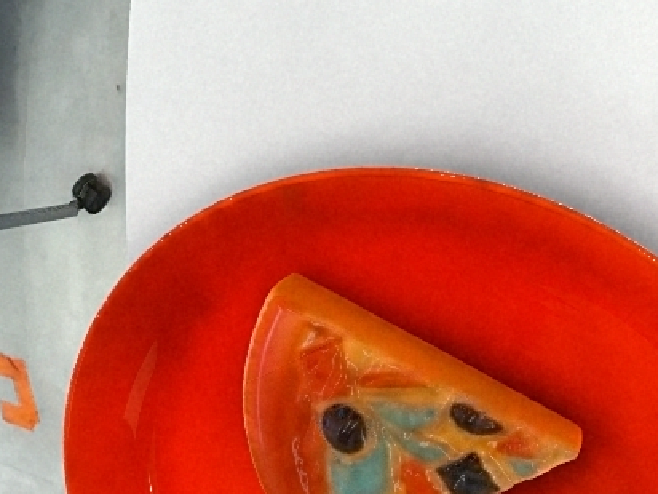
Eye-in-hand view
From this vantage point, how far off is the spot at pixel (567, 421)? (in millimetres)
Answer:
143 mm
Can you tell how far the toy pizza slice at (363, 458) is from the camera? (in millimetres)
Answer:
147 mm
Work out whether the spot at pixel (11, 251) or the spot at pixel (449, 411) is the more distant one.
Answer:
the spot at pixel (11, 251)
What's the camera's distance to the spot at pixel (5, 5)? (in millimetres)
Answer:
1226 mm
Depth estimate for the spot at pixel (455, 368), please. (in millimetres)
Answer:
146 mm
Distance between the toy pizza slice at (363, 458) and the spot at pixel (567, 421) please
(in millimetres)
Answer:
42 mm
